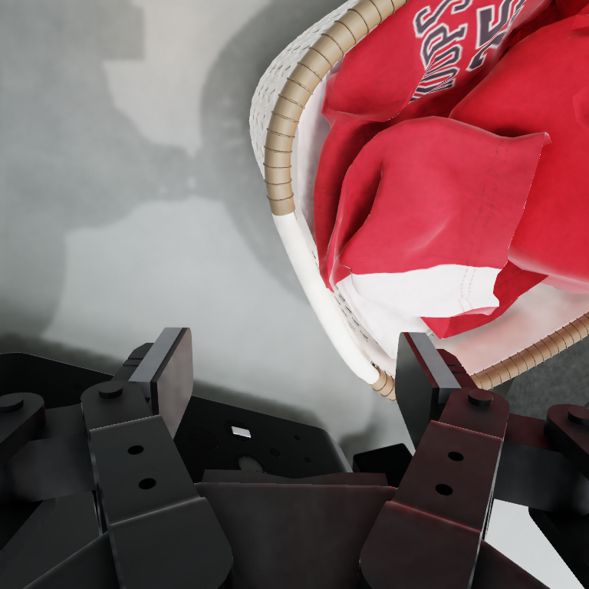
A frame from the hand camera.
Tell me the distance from the viewpoint to the surface at [58, 202]. (Unit: metres) Answer: 0.342
Tell me the distance from the viewpoint to the surface at [517, 7]. (Unit: metres) Answer: 0.218
Tell me the distance from the viewpoint to the surface at [304, 208]. (Unit: metres) Answer: 0.279
Tell me the distance from the viewpoint to the surface at [496, 23]. (Unit: metres) Answer: 0.215
Tell me the distance from the viewpoint to the surface at [189, 541]. (Unit: metres) Answer: 0.061
Tell me the distance from the viewpoint to the surface at [120, 65]. (Unit: metres) Answer: 0.317
